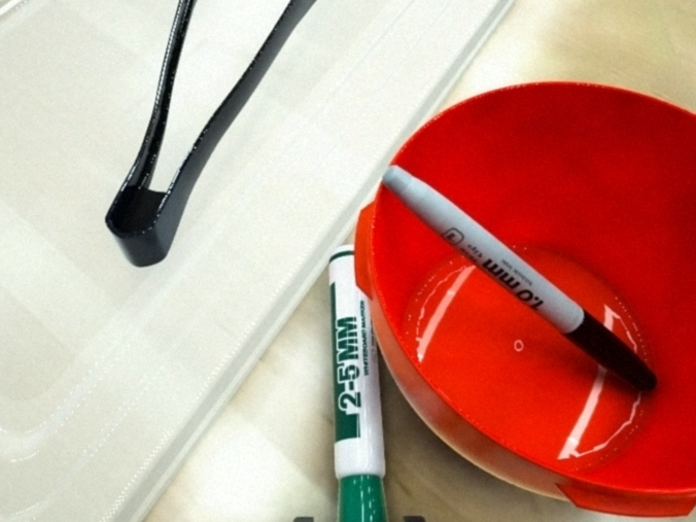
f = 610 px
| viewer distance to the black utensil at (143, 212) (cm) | 25.1 |
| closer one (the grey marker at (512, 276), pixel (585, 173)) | grey marker at (512, 276) |
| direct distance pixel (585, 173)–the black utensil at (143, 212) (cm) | 17.9 |
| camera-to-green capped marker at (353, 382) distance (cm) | 22.1 |
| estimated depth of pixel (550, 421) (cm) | 23.0 |
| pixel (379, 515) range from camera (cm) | 20.0 |
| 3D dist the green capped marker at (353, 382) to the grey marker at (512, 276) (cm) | 6.8 |
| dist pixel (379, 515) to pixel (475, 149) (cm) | 13.5 |
